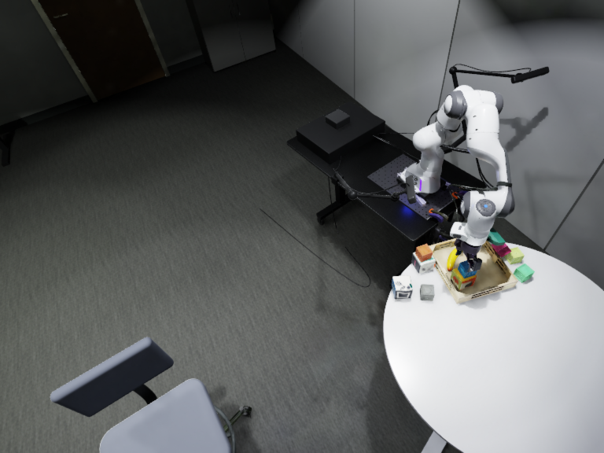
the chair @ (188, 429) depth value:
160 centimeters
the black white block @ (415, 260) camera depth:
174 centimeters
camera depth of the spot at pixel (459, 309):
163 centimeters
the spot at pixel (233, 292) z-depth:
268 centimeters
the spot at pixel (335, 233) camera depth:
292 centimeters
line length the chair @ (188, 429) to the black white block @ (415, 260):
127 centimeters
